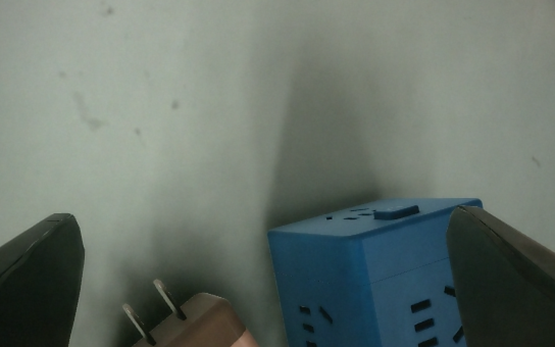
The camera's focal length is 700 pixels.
So is point column 81, row 330 further from the camera than 10 centimeters, would you say? Yes or no?
=> Yes
For the log: distance between point column 86, row 306 and point column 80, row 205? Use a full sentence.
=> The distance of point column 86, row 306 from point column 80, row 205 is about 3.4 centimeters.
Looking from the camera, how much further away is point column 218, row 208 than point column 386, row 308? Use a full sentence.
=> Along the depth axis, point column 218, row 208 lies beyond point column 386, row 308 by 4.0 centimeters.
what depth is point column 108, row 54 at
Use a full sentence.
=> The z-distance from the camera to point column 108, row 54 is 24.4 centimeters.
the depth at point column 86, row 306? Use a full sentence.
=> The scene depth at point column 86, row 306 is 23.8 centimeters.
From this vantage point, how far off is point column 138, row 165? Use a full sentence.
=> The scene depth at point column 138, row 165 is 24.7 centimeters.
What's the depth of point column 80, row 205 in this frame? Use a full sentence.
=> The scene depth at point column 80, row 205 is 23.8 centimeters.
I need the actual distance from point column 81, row 330 to point column 108, row 54, not the on-screen one. Use a full sentence.
=> The Euclidean distance from point column 81, row 330 to point column 108, row 54 measures 9.4 centimeters.
